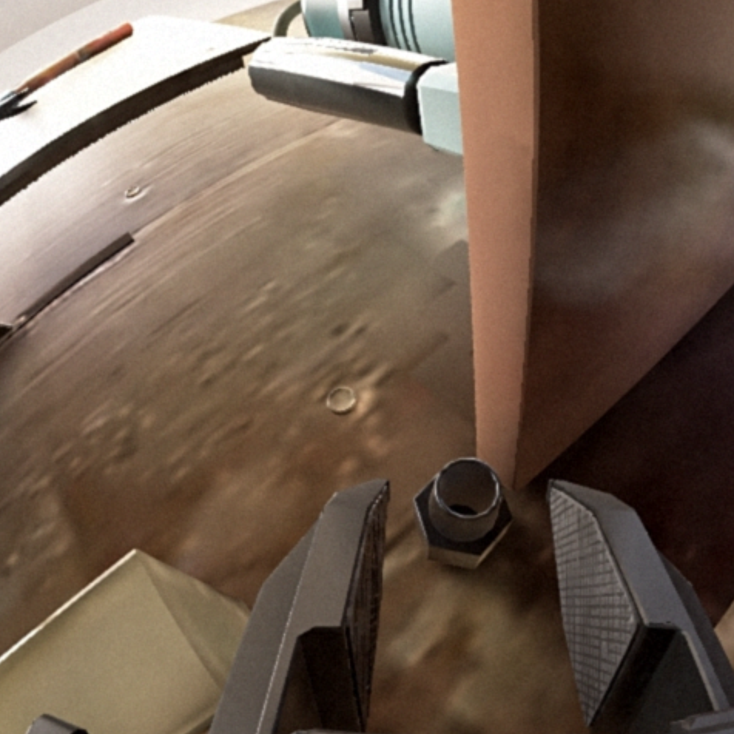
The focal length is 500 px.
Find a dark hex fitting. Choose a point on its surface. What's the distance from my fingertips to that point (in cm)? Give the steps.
Where the fingertips would meet: pixel (478, 473), depth ≈ 10.5 cm
Dark hex fitting: pixel (474, 542), depth ≈ 11.4 cm
Ahead = object depth - fingertip depth = 11.4 - 10.5 = 0.9 cm
Right of the fingertips ≈ 0.0 cm
Down from the fingertips ≈ 1.8 cm
Distance = sqrt(ahead^2 + right^2 + down^2) = sqrt(0.9^2 + 0.0^2 + 1.8^2) = 2.0 cm
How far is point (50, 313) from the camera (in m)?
0.174
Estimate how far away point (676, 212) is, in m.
0.097
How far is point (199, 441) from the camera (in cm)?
14.4
